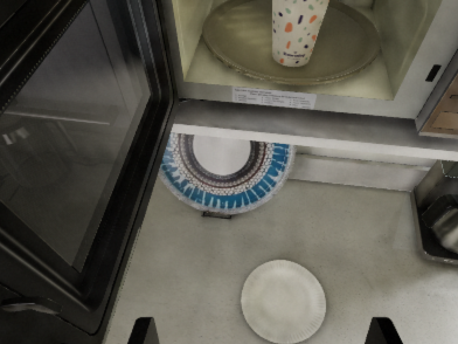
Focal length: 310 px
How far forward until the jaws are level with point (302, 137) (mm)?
372 mm
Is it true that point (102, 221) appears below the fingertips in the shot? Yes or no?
no
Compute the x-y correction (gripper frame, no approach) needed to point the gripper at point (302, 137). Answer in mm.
right by 80 mm; down by 48 mm
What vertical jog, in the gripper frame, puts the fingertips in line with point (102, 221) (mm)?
down by 62 mm
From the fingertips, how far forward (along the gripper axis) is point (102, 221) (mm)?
161 mm
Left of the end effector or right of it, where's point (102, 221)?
left
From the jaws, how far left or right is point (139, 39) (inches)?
left by 5.0 in
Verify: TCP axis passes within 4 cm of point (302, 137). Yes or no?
no
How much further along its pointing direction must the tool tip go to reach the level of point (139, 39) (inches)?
12.3 in
